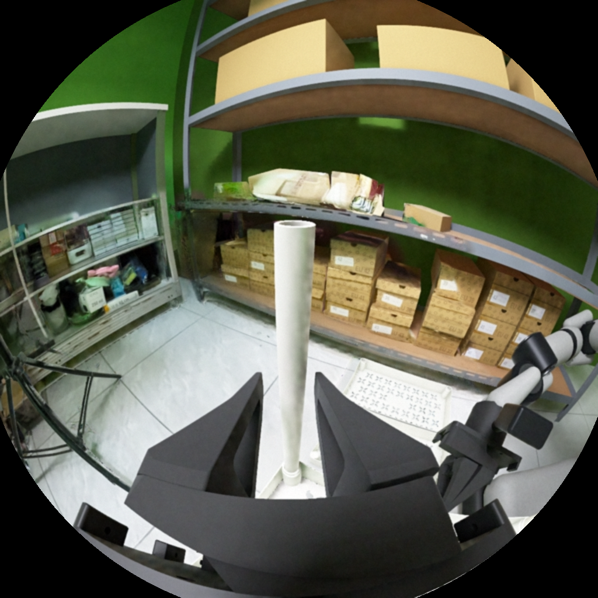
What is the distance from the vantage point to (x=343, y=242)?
2.232 feet

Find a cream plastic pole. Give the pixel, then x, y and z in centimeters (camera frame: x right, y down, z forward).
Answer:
[288,306], at (-0.4, 0.3, 8.5)

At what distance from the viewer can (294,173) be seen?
63.3 centimetres

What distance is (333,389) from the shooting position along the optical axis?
85mm

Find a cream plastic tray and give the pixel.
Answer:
(393,401)

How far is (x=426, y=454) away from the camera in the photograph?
0.04m

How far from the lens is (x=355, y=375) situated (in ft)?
2.32

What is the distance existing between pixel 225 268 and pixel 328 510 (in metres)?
1.08

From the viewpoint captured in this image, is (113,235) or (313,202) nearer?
(313,202)

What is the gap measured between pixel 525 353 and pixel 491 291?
0.42 m

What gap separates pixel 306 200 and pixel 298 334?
615mm

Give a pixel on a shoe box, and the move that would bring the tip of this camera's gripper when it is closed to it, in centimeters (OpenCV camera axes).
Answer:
(493, 324), offset (62.7, 3.7, 39.9)

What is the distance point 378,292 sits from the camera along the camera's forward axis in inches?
27.67

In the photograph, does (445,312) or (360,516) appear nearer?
(360,516)

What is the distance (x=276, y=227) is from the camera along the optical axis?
7.3cm

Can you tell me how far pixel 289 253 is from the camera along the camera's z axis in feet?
0.24

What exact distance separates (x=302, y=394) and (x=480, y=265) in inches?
33.03

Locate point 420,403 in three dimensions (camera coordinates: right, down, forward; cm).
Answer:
(39.2, 33.8, 58.3)

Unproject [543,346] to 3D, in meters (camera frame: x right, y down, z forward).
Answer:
(0.325, 0.063, 0.158)

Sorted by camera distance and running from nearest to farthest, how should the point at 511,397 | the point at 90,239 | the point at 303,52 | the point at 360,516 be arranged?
the point at 360,516 < the point at 511,397 < the point at 303,52 < the point at 90,239
